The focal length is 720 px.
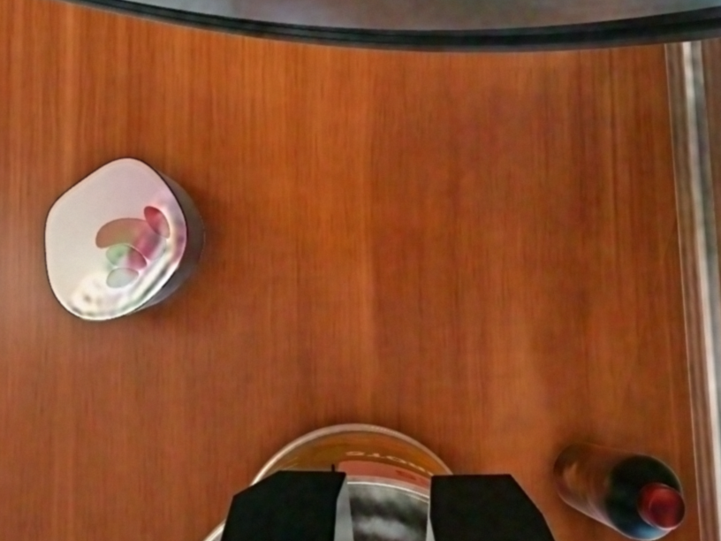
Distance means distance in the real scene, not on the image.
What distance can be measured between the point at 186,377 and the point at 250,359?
18 mm

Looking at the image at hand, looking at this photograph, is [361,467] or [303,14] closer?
[303,14]

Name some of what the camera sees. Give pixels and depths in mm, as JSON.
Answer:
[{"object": "small dark cylinder", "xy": [603, 484], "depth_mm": 153}]

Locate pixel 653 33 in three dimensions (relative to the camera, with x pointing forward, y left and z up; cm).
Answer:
(8.5, -3.5, 2.8)

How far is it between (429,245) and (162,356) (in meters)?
0.081

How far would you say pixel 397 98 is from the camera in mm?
210

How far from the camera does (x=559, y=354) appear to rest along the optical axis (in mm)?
202

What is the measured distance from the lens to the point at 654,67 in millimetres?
211

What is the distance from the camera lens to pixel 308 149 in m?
0.209

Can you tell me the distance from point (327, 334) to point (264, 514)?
114 millimetres

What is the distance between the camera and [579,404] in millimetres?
200

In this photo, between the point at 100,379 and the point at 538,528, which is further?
the point at 100,379

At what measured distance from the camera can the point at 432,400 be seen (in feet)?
0.658

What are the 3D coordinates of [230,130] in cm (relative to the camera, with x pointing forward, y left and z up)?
(20.9, 3.7, 4.0)

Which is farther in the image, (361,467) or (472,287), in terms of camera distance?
(472,287)

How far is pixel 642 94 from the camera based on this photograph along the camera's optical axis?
21.0 cm

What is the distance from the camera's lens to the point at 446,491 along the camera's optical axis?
97 mm

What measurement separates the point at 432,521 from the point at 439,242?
0.120m
